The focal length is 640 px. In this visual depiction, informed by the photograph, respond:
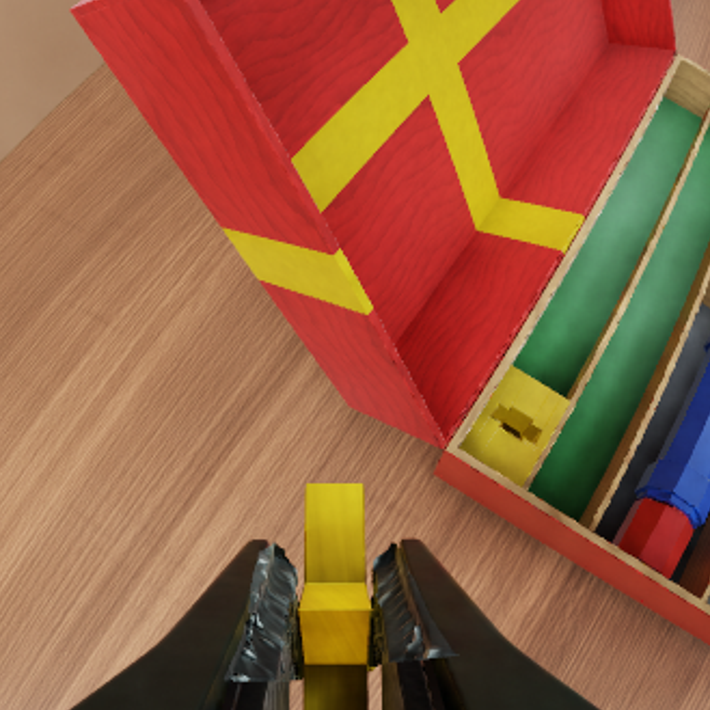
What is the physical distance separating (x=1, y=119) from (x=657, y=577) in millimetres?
422

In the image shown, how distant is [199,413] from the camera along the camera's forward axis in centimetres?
28.5

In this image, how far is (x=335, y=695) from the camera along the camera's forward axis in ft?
0.259

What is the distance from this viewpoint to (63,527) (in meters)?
0.264

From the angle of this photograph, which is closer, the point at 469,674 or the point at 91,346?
the point at 469,674

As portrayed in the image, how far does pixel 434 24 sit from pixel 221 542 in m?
0.230

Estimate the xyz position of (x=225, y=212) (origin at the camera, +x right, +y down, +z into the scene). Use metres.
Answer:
(-0.037, -0.041, 0.177)

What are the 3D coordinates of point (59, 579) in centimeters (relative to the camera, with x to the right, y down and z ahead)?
(-13.3, 10.0, 25.4)

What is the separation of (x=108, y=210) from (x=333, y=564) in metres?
0.300

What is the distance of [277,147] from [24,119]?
12.20 inches

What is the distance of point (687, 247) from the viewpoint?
1.018ft

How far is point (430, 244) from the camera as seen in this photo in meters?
0.268

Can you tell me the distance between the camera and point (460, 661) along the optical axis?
56 mm

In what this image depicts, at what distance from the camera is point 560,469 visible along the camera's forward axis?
0.264m

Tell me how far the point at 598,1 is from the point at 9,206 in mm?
375

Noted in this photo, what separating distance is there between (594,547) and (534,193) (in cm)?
16.7

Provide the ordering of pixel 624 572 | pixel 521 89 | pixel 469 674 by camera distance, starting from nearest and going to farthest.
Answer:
pixel 469 674 < pixel 624 572 < pixel 521 89

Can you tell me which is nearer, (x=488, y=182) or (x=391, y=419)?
(x=391, y=419)

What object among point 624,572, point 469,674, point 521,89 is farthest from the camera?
point 521,89

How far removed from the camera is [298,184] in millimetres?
143

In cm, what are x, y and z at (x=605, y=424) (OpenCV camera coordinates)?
(11.3, 3.1, 27.2)

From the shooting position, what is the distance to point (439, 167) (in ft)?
0.842

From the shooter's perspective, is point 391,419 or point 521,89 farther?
point 521,89
